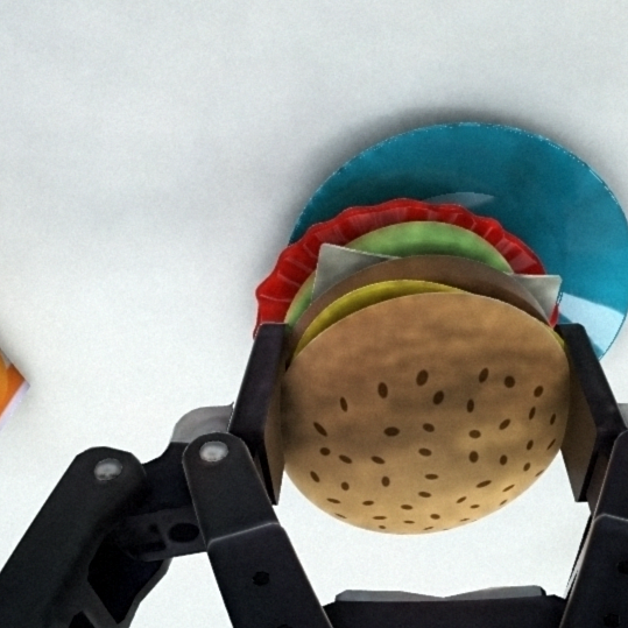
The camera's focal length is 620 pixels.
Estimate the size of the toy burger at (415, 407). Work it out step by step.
Physical size ≈ 7.7 cm
Endpoints: (397, 199), (427, 533)
Size in the image = √((427 − 397)² + (533 − 199)²) = 335 px
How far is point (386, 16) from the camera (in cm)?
14.3
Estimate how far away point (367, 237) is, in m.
0.143
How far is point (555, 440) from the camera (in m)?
0.125
